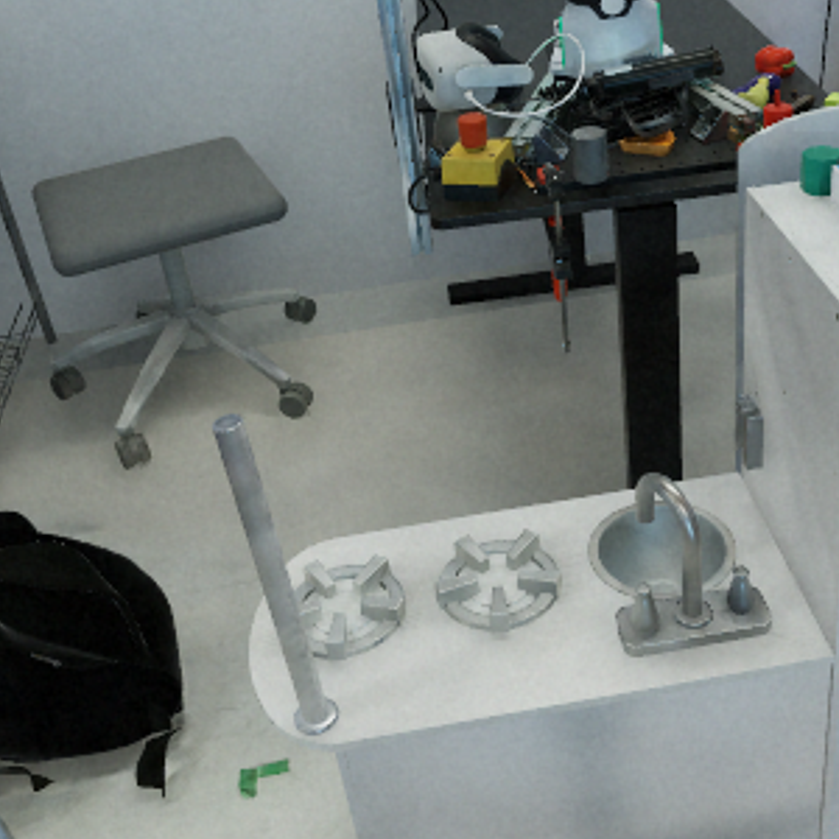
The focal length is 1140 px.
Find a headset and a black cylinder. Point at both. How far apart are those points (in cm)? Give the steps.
Headset: pixel (440, 68), depth: about 155.6 cm
Black cylinder: pixel (706, 68), depth: about 161.0 cm
Gap across the image: about 37.2 cm
Depth gap = 161.0 - 155.6 = 5.4 cm
Total distance = sqrt(gap across the image^2 + depth gap^2) = sqrt(37.2^2 + 5.4^2) = 37.6 cm
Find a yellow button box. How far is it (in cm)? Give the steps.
Location: (490, 177)
Opposite edges: (479, 112), (479, 201)
Span in pixels = 201 - 112 = 89 px
Real span: about 11.2 cm
Distance from the camera = focal length * real span / span in pixels = 1140 * 11.2 / 89 = 143.5 cm
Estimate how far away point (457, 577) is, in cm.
126.4
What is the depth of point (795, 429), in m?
1.13
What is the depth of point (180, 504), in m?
2.15
